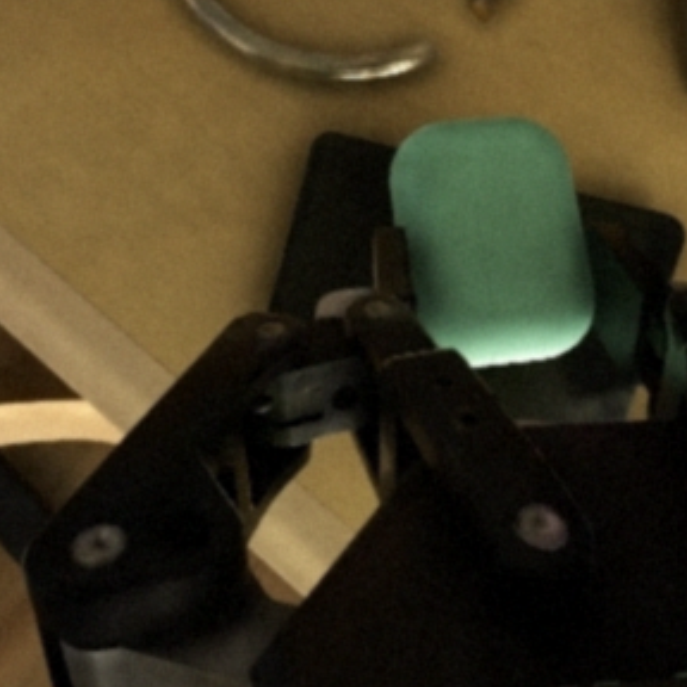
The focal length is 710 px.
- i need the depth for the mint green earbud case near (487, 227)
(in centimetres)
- 15.7 cm
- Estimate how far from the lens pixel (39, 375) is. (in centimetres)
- 51.4 cm
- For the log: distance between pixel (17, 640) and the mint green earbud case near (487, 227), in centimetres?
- 99.7 cm
